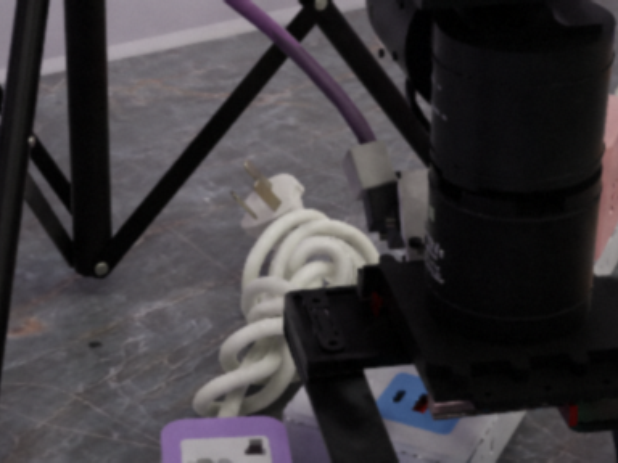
Q: From this vantage point, how far off is the spot at <568, 176> in millimeters?
A: The camera is 535 mm from the spot at <568, 176>.
Q: Which is the more distant of the spot at <554, 359> and the black music stand at <94, 180>?
A: It would be the black music stand at <94, 180>.
Q: Under 1500 mm from the camera, the spot at <288, 240>? Answer yes or no.
A: Yes
Q: If I'm looking through this camera, how far away is the spot at <100, 304> in millimeters?
A: 796 mm, roughly.
Q: In this photo, does the spot at <226, 317> lie less than 500 mm from the point the shot was taken from? Answer yes or no.
A: No
Q: distance from camera to the spot at <70, 452> in millimeters?
A: The depth is 692 mm.
